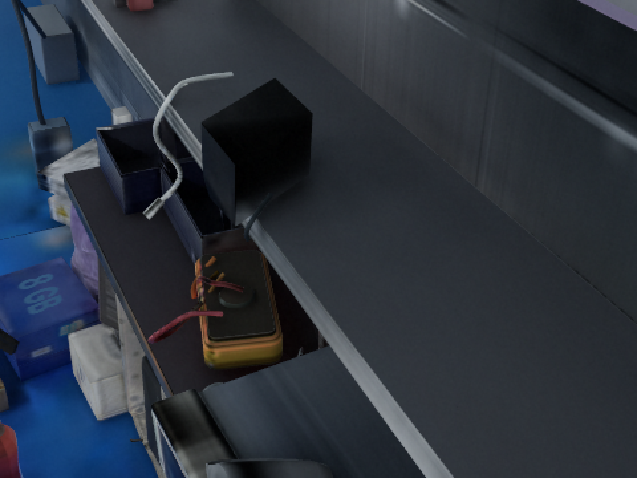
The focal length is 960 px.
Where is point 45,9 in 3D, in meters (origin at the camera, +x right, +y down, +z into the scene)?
(-0.805, -0.676, 2.812)

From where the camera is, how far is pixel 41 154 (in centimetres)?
222.5

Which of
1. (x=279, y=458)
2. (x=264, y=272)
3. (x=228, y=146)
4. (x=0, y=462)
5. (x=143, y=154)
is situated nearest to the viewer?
(x=279, y=458)

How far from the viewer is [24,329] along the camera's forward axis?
166.5cm

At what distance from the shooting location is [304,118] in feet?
3.058

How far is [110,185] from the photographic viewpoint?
1.392m

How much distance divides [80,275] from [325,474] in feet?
3.743

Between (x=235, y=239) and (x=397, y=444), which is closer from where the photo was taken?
(x=397, y=444)

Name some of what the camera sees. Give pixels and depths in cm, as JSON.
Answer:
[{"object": "multimeter", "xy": [246, 298], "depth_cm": 109.2}, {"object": "small white box", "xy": [100, 348], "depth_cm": 165.0}]

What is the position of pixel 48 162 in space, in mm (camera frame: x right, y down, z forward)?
(-636, -180, 2243)

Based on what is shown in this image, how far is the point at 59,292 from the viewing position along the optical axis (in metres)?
1.756

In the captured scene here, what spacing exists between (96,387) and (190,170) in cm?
46.2

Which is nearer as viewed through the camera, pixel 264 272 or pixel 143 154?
pixel 264 272

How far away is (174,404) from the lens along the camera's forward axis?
35.12 inches

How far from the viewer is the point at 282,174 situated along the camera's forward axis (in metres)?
0.943

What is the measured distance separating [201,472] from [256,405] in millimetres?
94

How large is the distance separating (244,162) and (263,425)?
242 millimetres

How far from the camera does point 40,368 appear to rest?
1.711 m
